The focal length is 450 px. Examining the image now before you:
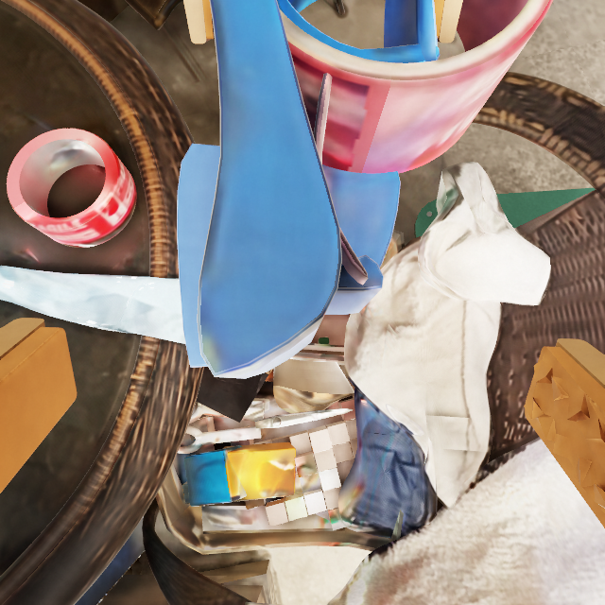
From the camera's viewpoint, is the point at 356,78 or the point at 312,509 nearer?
the point at 356,78

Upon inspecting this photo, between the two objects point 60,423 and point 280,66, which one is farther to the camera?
point 60,423

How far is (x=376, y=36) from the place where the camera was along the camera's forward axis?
1308mm

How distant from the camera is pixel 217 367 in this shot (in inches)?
3.49

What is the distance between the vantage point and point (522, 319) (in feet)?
1.827

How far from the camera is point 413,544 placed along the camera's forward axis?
1.587 ft

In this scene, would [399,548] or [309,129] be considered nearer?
[309,129]

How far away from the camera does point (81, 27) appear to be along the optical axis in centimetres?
48.8

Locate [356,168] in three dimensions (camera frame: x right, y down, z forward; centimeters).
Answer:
(1.8, -4.5, 15.3)

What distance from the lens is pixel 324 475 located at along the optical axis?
54.5 cm

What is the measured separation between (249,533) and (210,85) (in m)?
1.166

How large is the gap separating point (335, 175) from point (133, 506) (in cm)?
36.0

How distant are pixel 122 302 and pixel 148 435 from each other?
12.3 centimetres

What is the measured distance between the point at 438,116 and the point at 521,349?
49.7 centimetres

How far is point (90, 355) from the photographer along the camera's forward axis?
413 mm

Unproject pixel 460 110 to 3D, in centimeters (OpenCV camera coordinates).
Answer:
(4.5, -5.5, 12.9)

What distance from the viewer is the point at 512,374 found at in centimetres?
55.5

